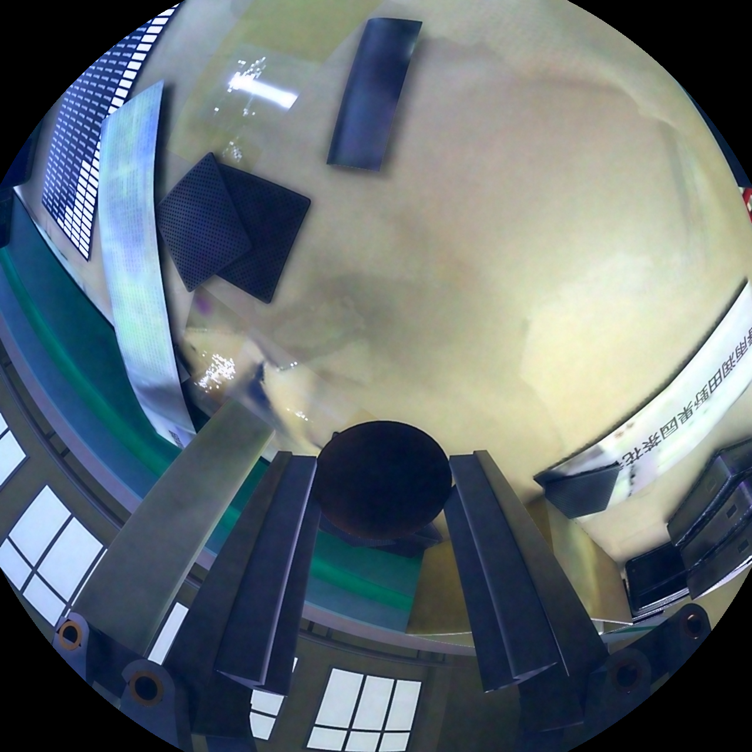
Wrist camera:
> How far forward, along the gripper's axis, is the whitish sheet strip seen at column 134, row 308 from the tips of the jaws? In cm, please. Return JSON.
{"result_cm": 8.3}
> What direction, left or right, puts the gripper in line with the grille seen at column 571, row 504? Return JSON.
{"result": "right"}
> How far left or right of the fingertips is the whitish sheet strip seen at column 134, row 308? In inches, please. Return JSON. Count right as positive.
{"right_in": -6.4}
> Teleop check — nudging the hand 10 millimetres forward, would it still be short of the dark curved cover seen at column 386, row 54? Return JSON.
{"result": true}
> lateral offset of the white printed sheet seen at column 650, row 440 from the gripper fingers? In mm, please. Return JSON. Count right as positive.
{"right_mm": 167}
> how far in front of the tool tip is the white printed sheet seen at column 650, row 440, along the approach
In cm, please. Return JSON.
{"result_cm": 3.0}
